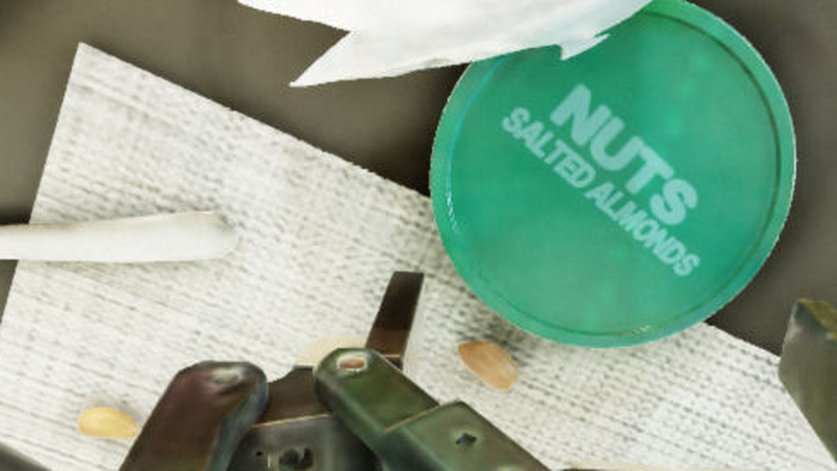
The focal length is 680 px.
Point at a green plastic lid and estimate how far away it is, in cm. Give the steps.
Location: (689, 152)
Opposite edges: (442, 245), (790, 120)
Span in pixels = √((790 - 442)² + (245 - 120)²) = 370 px
Real span ≈ 8.7 cm
Distance from the camera = focal length × real span / span in pixels = 680 × 8.7 / 370 = 16.0 cm
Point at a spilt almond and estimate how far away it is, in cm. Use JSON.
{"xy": [86, 425], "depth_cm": 18.3}
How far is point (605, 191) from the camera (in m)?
0.163
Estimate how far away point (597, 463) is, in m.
0.098
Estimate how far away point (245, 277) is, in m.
0.175
